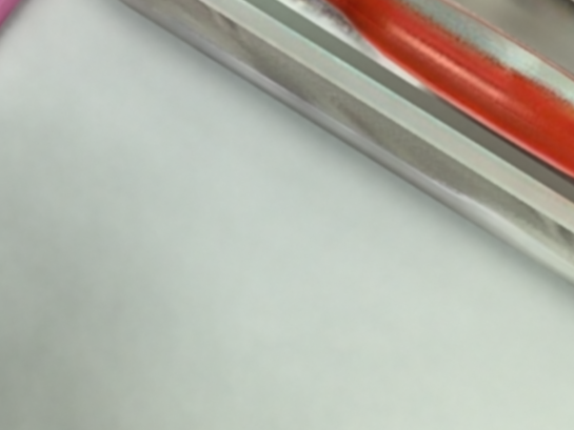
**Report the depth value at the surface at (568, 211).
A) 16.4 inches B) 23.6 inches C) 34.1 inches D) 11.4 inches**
A) 16.4 inches

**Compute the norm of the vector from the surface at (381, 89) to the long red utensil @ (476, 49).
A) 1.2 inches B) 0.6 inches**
A) 1.2 inches

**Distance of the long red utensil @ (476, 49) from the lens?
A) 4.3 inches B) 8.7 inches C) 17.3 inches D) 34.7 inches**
C) 17.3 inches

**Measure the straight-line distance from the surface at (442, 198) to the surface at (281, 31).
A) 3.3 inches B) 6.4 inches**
A) 3.3 inches

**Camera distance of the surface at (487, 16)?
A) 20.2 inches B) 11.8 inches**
A) 20.2 inches

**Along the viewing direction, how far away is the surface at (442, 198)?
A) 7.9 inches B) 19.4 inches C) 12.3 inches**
B) 19.4 inches

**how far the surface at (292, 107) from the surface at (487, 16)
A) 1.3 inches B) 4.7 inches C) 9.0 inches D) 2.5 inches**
D) 2.5 inches

